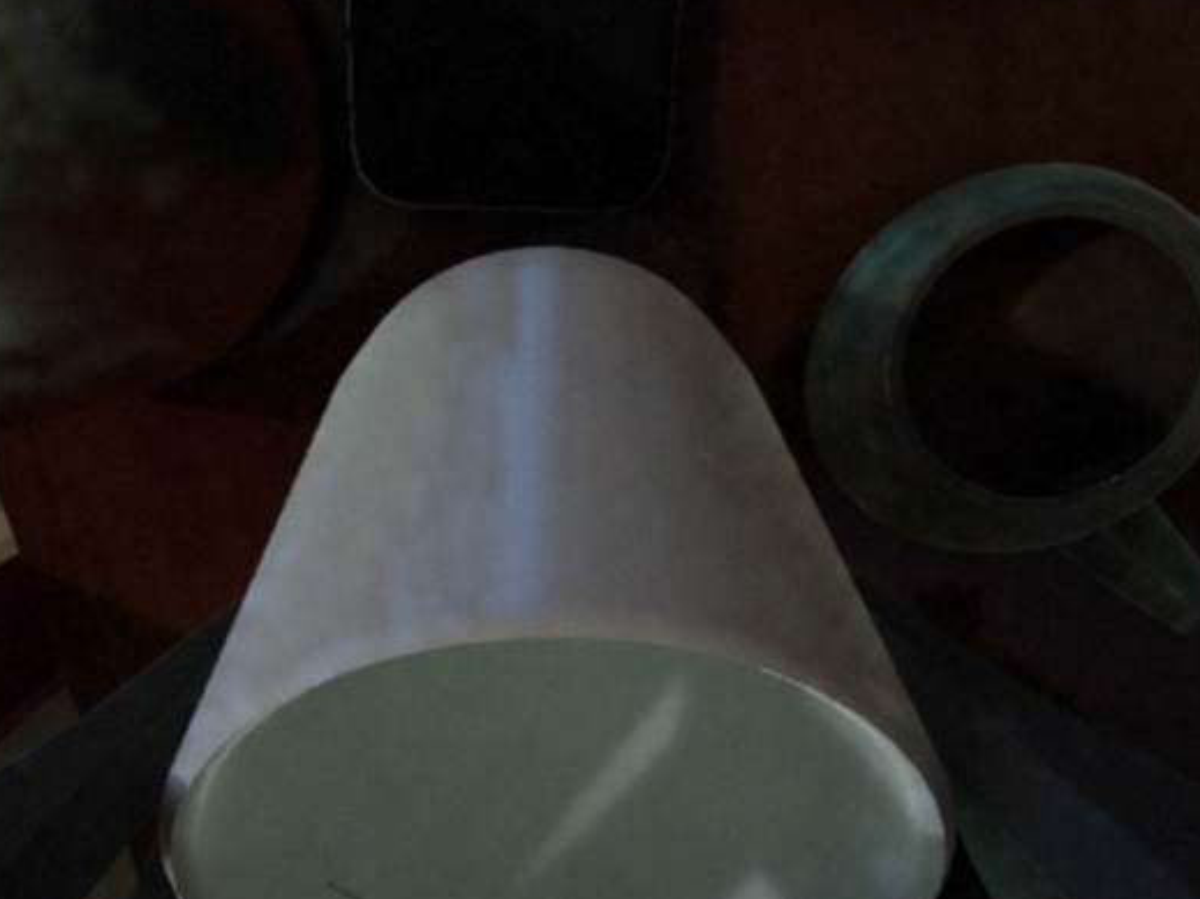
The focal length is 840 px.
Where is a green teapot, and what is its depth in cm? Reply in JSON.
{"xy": [953, 391], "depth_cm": 24.1}
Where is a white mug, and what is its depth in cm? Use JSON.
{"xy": [539, 562], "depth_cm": 6.6}
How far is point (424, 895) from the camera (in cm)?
11.3
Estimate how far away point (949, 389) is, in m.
0.24
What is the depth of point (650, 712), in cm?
13.7
